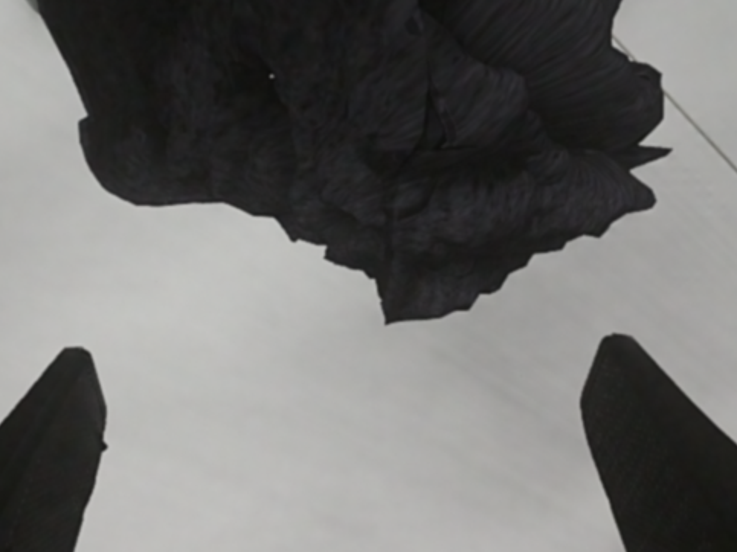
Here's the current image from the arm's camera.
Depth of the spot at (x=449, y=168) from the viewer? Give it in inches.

6.4

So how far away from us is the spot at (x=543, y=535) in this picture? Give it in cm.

42.7

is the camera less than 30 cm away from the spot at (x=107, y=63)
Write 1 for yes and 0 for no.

1

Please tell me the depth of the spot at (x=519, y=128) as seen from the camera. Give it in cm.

15.4

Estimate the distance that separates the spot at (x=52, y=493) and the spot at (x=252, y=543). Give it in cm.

33.1

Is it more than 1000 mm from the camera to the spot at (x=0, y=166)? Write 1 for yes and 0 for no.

0

